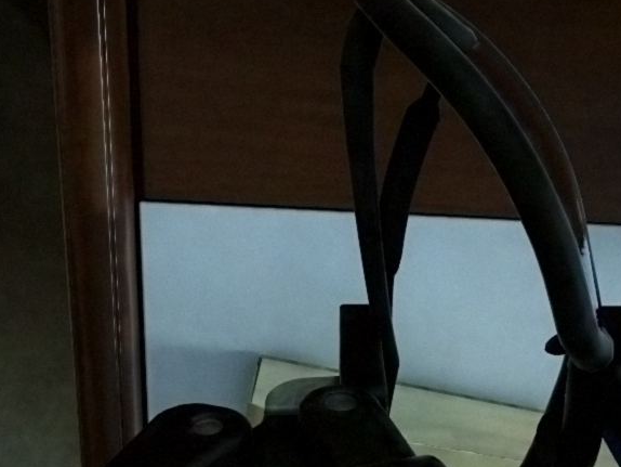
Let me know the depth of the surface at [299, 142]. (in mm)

The z-distance from the camera to the surface at [299, 142] is 231 mm.

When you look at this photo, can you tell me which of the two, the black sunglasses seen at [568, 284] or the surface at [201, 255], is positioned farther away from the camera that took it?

Between the black sunglasses seen at [568, 284] and the surface at [201, 255], the object deeper in the scene is the surface at [201, 255].

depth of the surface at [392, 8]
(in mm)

In camera coordinates, the surface at [392, 8] has a depth of 128 mm.

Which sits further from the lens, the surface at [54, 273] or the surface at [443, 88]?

Of the pair the surface at [443, 88] and the surface at [54, 273], the one farther out is the surface at [54, 273].

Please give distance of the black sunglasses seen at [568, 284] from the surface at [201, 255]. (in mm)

The surface at [201, 255] lies at a distance from the black sunglasses seen at [568, 284] of about 136 mm.

